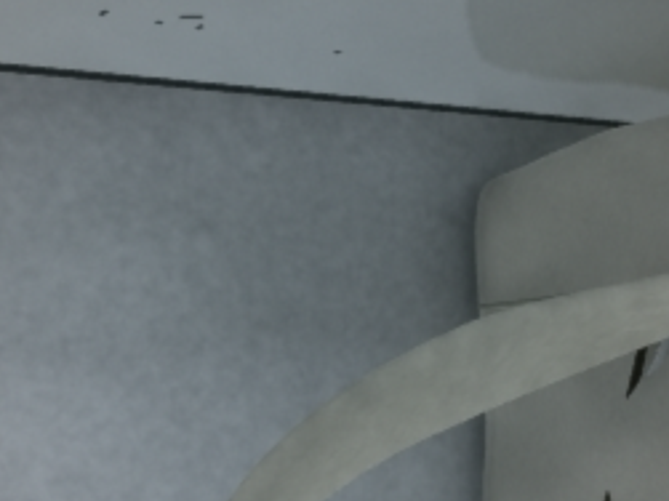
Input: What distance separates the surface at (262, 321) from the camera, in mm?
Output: 293 millimeters
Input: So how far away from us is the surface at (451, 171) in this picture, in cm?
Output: 33.6 centimeters
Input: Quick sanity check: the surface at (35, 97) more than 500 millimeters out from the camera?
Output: no
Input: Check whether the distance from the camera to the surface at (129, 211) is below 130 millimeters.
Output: no
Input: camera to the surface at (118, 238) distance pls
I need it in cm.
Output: 27.5 centimeters
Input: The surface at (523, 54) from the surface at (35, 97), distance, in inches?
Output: 6.1 inches
